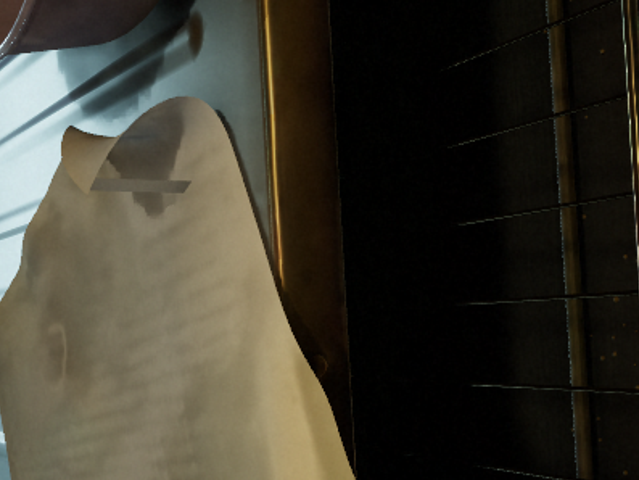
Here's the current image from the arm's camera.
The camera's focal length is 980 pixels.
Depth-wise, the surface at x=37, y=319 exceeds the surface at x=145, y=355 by 77 mm.
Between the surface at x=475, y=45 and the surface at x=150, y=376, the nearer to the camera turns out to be the surface at x=150, y=376.
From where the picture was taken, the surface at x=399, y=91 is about 475 mm away.
